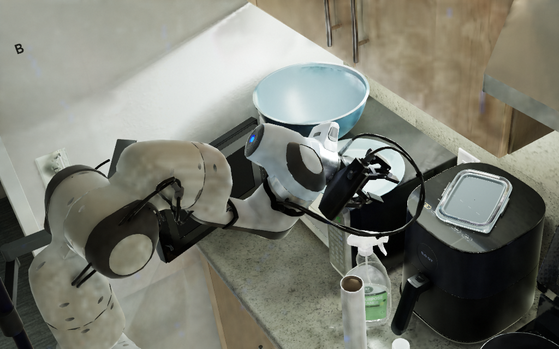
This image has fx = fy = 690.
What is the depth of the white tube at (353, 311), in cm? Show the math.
True span: about 4.7 cm
Opposite edges: (342, 312), (365, 311)
Span in pixels = sqrt((365 - 342)^2 + (312 - 311)^2) = 23 px
Depth = focal length * true span / span in pixels = 690 * 4.7 / 23 = 141.0 cm
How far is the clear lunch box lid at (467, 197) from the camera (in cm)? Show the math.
True span: about 14.0 cm
Opposite edges: (443, 191), (505, 208)
Span in pixels = sqrt((505 - 443)^2 + (208 - 191)^2) = 64 px
Depth = focal length * true span / span in pixels = 690 * 14.0 / 64 = 150.9 cm
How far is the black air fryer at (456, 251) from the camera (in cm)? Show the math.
True span: about 29.2 cm
Opposite edges: (404, 244), (538, 262)
Span in pixels = sqrt((538 - 404)^2 + (262 - 244)^2) = 135 px
Depth = focal length * true span / span in pixels = 690 * 29.2 / 135 = 149.2 cm
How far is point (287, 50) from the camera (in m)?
1.93
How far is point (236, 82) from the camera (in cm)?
188.9
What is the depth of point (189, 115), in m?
1.86
